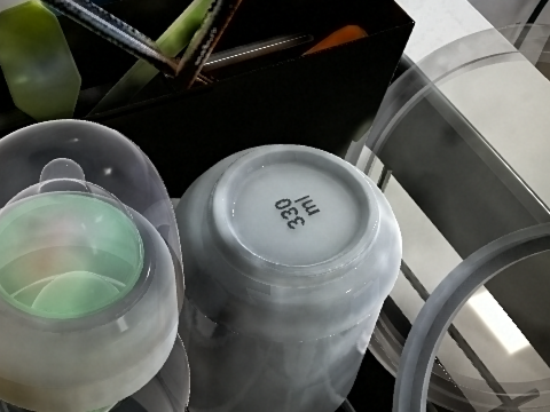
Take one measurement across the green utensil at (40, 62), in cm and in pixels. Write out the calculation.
Physical size ~ 2.5 cm
Edges: (4, 76), (70, 52)
Apparent size = sqrt((70 - 4)**2 + (76 - 52)**2) = 70 px
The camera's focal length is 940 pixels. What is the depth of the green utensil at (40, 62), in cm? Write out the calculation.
Distance from the camera = focal length * physical size / apparent size = 940 * 2.5 / 70 = 33.6 cm
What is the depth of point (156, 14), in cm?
36.9
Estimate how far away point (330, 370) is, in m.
0.327
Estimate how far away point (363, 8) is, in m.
0.385
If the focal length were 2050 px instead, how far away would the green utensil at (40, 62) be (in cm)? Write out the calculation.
Distance from the camera = focal length * physical size / apparent size = 2050 * 2.5 / 70 = 73.2 cm
